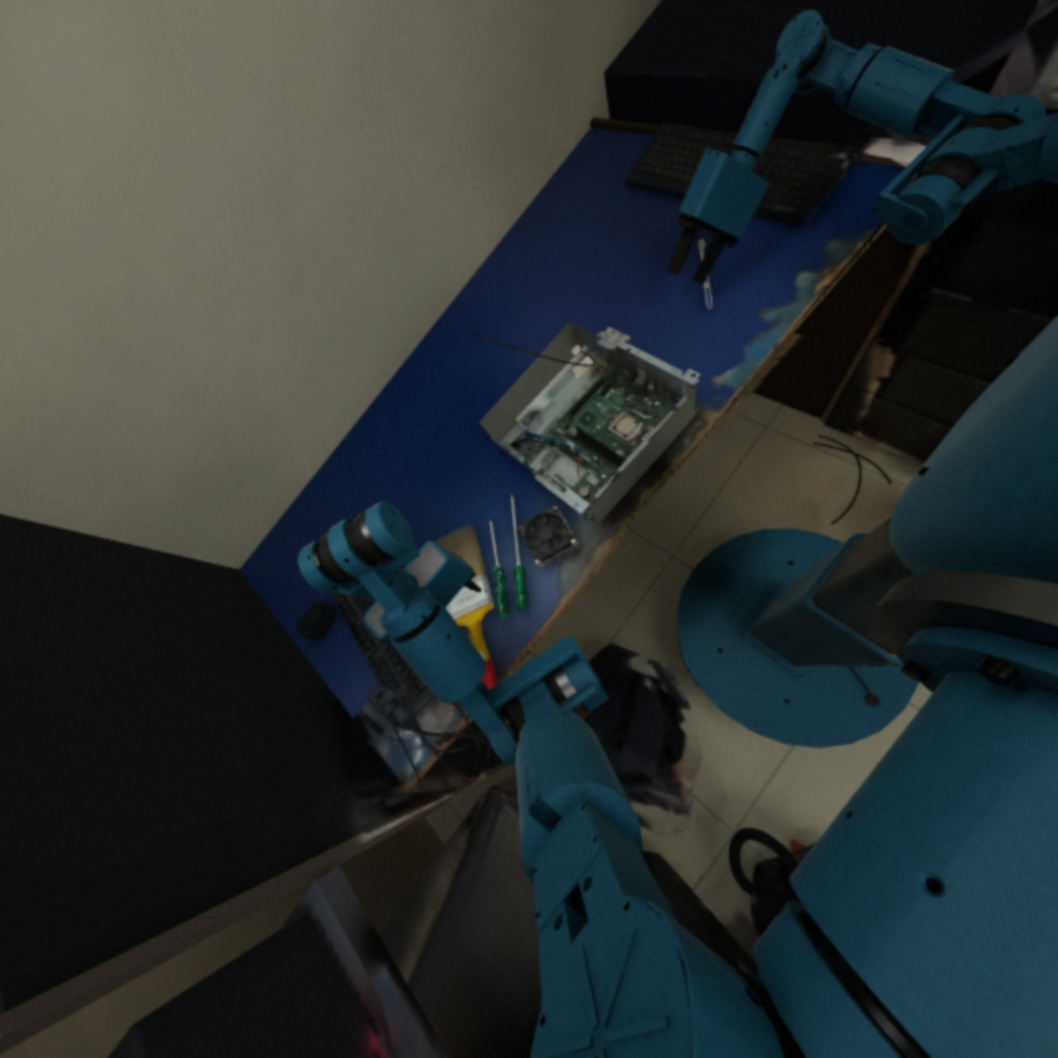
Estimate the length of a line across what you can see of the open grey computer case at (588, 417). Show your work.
Physical size ~ 30.0 cm
Edges: (534, 478), (646, 353)
Size in pixels = sqrt((646 - 534)**2 + (478 - 353)**2) = 168 px
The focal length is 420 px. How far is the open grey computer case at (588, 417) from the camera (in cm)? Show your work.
Depth = focal length * physical size / size in pixels = 420 * 30.0 / 168 = 75.0 cm
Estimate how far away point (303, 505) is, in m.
1.049
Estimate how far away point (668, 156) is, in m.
0.968
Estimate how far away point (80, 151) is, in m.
0.557
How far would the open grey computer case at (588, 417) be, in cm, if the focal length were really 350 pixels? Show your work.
Depth = focal length * physical size / size in pixels = 350 * 30.0 / 168 = 62.5 cm
